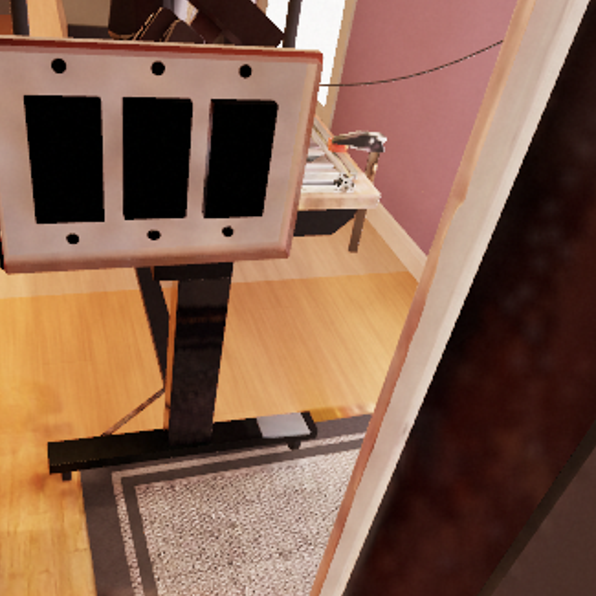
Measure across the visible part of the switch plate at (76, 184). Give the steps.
Physical size: about 12.4 cm
Opposite edges: (136, 267), (146, 42)
Size in the image = sqrt((146 - 136)^2 + (267 - 42)^2) = 225 px
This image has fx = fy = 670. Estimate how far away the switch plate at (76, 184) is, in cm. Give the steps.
Depth = focal length * physical size / size in the image = 670 * 12.4 / 225 = 36.9 cm
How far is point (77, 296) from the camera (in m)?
2.128
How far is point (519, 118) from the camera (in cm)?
42.8
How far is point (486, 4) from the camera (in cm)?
196.0
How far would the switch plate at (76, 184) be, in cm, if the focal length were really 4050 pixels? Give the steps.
Depth = focal length * physical size / size in the image = 4050 * 12.4 / 225 = 223.2 cm
